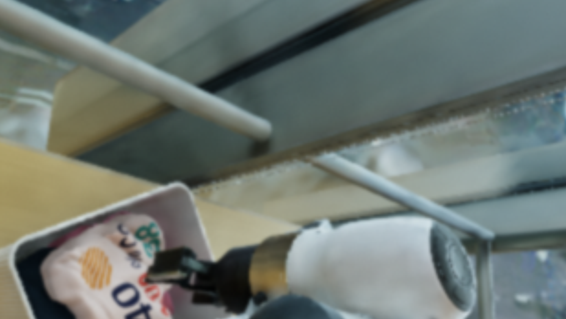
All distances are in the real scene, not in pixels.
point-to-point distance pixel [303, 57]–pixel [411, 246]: 548 millimeters
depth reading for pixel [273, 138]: 874 millimeters
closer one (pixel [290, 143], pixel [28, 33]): Pixel [28, 33]
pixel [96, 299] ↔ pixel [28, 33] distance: 328 millimeters
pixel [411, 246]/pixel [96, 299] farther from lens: Pixel [96, 299]
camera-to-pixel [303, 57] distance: 883 millimeters
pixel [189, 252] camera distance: 516 millimeters
